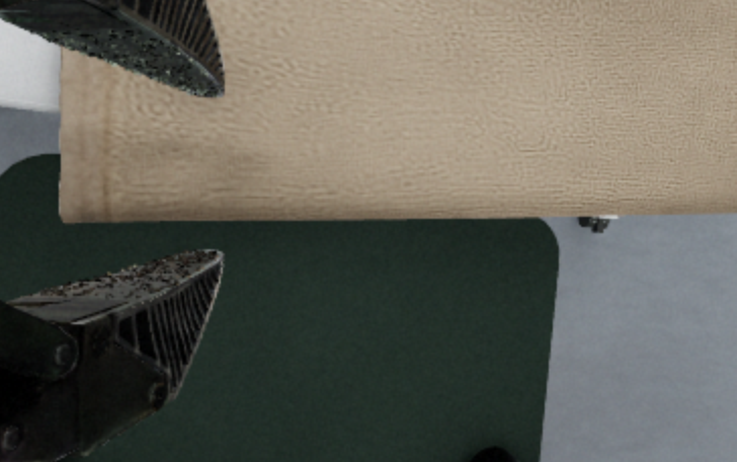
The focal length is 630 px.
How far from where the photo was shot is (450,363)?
29.13 inches

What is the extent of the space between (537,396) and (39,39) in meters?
0.691

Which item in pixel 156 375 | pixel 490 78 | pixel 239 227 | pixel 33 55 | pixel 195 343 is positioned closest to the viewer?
pixel 156 375

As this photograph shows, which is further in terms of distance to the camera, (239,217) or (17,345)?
(239,217)

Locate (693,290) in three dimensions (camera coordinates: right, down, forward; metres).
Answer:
(0.644, 0.120, 1.193)

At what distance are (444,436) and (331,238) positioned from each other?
0.876 ft

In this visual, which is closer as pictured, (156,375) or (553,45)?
(156,375)

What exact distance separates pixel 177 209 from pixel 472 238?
0.557 metres

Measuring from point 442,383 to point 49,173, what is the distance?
0.458m

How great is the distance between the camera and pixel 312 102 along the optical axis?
22.0 cm

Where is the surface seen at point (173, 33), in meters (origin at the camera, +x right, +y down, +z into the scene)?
(-0.045, -0.046, 0.153)

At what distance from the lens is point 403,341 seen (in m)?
0.725

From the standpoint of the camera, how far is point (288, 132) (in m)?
0.218

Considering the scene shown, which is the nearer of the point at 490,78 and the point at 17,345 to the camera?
the point at 17,345

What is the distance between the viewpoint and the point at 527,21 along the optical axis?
23.8 cm

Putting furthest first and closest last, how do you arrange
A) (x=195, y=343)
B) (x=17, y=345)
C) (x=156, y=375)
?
(x=195, y=343), (x=156, y=375), (x=17, y=345)

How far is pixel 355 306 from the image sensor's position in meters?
0.710

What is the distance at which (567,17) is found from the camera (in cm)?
24.2

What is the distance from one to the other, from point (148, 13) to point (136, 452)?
61.6 cm

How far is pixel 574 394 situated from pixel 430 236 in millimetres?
594

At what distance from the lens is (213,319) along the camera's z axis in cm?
67.8

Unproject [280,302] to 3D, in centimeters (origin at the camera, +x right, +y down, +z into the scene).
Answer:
(-9.0, 7.5, 69.2)

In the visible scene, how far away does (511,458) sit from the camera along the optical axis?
0.734 metres
